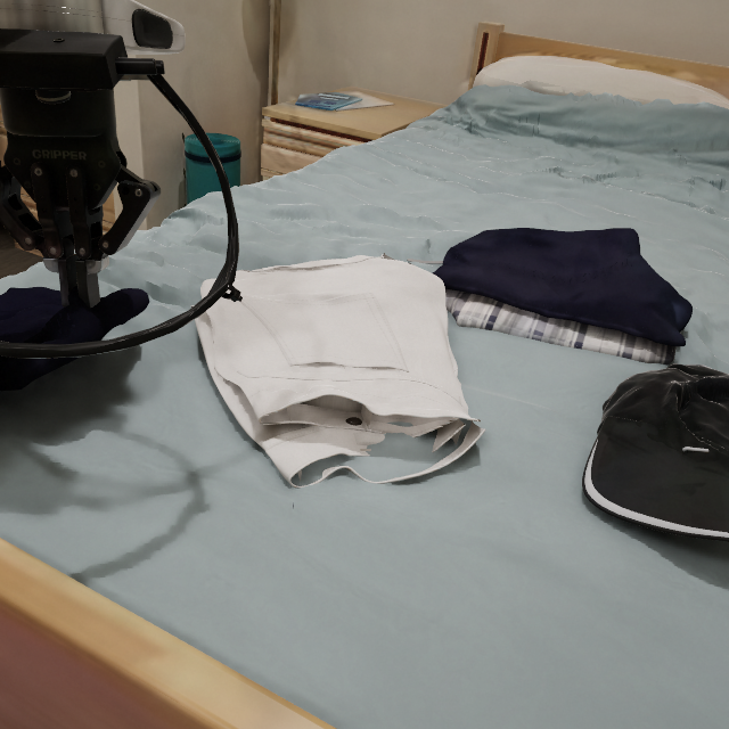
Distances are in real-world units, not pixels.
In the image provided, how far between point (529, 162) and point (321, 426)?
107.4cm

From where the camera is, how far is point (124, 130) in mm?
2174

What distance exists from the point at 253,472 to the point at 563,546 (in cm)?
23.2

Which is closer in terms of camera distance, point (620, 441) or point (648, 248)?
point (620, 441)

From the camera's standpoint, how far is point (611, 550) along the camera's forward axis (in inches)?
19.58

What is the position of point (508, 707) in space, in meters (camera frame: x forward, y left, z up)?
(0.395, -0.081, -0.192)

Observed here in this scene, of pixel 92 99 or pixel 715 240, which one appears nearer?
pixel 92 99

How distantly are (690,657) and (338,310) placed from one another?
1.491 ft

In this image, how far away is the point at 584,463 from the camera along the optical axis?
59.3 cm

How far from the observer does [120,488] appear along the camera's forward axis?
0.51 meters

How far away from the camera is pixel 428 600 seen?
454 millimetres

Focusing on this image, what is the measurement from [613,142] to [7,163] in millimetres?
1342

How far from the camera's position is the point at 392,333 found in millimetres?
736

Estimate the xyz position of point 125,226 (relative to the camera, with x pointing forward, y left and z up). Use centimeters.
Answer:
(51.5, 17.4, 10.1)

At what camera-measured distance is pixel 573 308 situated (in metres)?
0.79

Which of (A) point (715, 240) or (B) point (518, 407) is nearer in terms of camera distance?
(B) point (518, 407)

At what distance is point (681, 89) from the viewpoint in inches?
64.82
